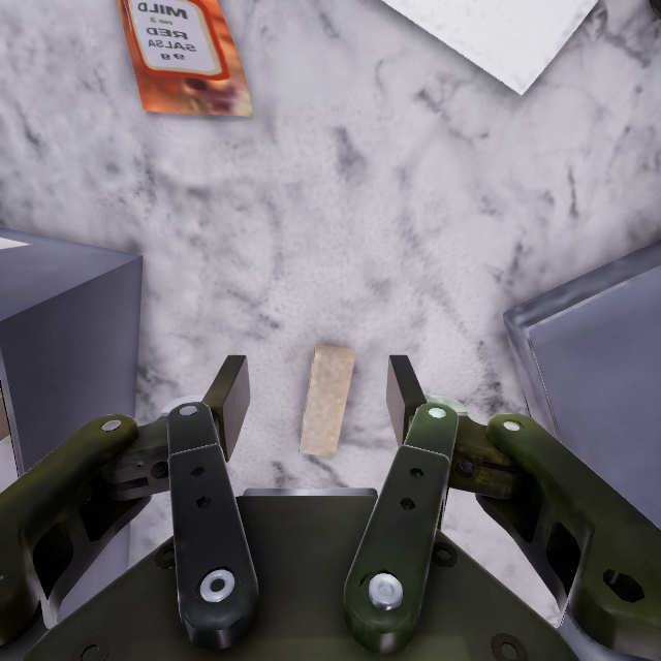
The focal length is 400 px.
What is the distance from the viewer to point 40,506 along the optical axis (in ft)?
0.27

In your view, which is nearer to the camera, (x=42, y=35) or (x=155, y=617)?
(x=155, y=617)

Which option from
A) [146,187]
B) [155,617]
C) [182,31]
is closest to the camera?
[155,617]

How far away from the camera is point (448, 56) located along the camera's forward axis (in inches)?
8.13

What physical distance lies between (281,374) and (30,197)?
17.5cm

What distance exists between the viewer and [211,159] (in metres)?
0.22

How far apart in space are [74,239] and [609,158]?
1.010 ft

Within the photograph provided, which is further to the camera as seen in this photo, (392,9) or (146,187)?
(146,187)

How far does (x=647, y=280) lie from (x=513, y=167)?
97 mm

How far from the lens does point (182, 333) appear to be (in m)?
0.26

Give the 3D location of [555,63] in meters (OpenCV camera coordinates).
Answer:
(0.116, -0.138, 0.209)

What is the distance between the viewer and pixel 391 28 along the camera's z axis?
20.2 centimetres

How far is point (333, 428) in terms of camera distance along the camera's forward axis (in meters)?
0.27

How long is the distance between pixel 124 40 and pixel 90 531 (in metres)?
0.22

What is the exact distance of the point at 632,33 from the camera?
20.5 centimetres

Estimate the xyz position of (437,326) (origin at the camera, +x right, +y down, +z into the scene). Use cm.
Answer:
(6.9, -0.2, 26.0)

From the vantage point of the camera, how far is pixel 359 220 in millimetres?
235
